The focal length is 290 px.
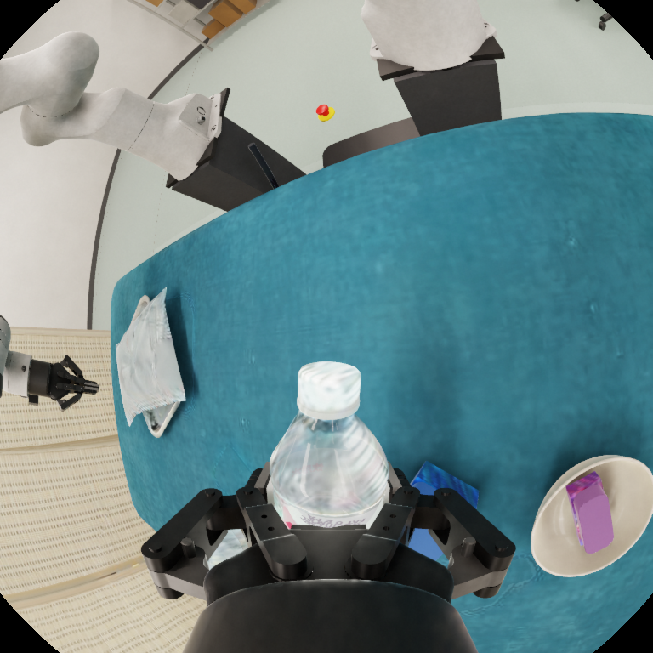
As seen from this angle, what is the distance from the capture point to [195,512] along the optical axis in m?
0.099

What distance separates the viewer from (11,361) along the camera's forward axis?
32.2 centimetres

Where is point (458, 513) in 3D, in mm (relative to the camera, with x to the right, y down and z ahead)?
(57, 81, 98)

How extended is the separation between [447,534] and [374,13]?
0.474 meters

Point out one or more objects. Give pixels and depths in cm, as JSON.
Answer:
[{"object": "grey bag", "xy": [161, 382], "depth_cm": 41.3}, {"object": "purple block", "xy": [592, 491], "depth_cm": 13.2}]

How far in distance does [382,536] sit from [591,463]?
0.184 m

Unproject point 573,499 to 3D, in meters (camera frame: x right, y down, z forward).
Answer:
(0.203, 0.142, 0.146)

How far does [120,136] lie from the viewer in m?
0.337

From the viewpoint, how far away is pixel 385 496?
139mm

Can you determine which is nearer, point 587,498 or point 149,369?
point 587,498

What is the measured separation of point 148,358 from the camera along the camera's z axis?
43.9 centimetres

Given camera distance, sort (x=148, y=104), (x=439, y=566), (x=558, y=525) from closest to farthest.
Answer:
(x=439, y=566), (x=558, y=525), (x=148, y=104)

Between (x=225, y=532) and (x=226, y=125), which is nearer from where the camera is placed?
(x=225, y=532)

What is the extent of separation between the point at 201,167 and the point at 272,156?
211 mm

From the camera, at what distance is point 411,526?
11.6 centimetres

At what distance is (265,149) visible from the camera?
1.958 feet

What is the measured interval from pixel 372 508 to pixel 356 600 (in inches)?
4.10

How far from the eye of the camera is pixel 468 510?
3.90 inches
